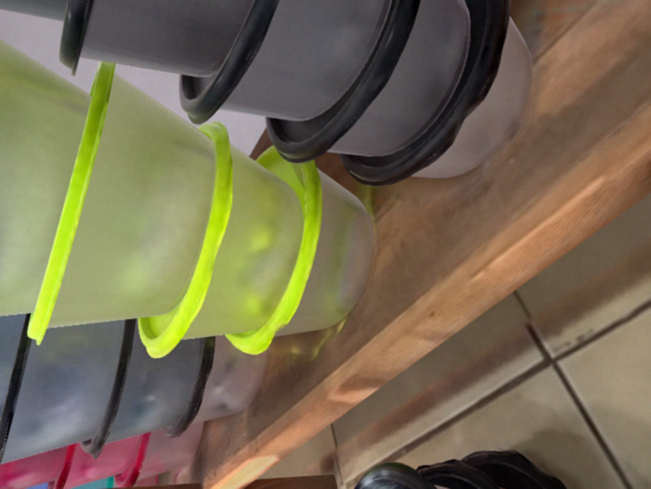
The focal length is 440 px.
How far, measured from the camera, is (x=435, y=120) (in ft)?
0.807

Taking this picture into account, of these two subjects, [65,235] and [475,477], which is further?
[475,477]

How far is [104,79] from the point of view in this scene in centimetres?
22.9

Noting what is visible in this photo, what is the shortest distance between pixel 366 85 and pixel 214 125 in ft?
0.454

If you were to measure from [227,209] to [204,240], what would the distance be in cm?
2.2

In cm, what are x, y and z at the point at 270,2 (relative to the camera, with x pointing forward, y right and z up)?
(16.4, -2.0, 8.9)

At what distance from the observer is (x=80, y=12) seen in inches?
5.82

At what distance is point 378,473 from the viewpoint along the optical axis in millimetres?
324

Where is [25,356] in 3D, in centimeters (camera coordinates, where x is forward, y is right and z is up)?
(31.9, -21.6, -8.0)

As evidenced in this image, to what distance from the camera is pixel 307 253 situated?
0.963 feet

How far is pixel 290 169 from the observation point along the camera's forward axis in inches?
13.86

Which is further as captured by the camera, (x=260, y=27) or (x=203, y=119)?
(x=203, y=119)

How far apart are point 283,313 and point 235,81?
6.51 inches

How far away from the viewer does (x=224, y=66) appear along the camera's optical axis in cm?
18.0

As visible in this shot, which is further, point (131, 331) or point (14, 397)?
point (131, 331)

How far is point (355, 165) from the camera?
29.1 cm

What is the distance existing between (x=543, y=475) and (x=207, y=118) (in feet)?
1.170

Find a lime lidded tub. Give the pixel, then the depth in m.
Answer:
(141, 157), 0.232 m
